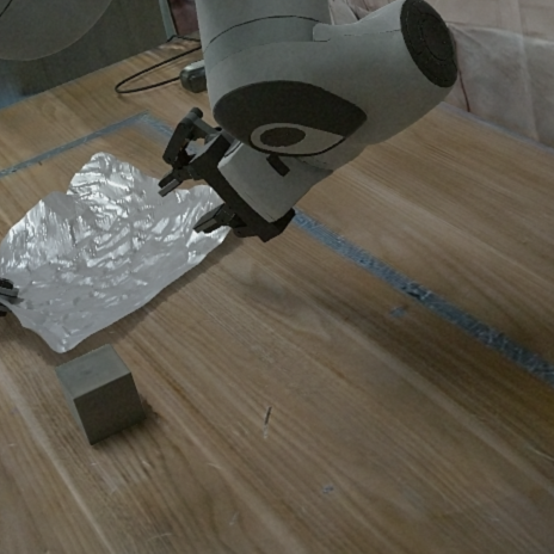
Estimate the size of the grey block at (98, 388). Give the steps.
Real span ≈ 7.3 cm
Edge pixels: (83, 354), (118, 431)
Span in pixels = √((118 − 83)² + (431 − 354)²) = 85 px
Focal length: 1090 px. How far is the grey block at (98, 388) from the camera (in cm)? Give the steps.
Depth = focal length × real span / span in pixels = 1090 × 7.3 / 85 = 93.6 cm
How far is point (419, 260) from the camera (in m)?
1.05
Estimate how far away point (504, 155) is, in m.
1.18
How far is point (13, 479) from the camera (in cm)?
90.5
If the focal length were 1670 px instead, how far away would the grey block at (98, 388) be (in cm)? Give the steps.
Depth = focal length × real span / span in pixels = 1670 × 7.3 / 85 = 143.4 cm
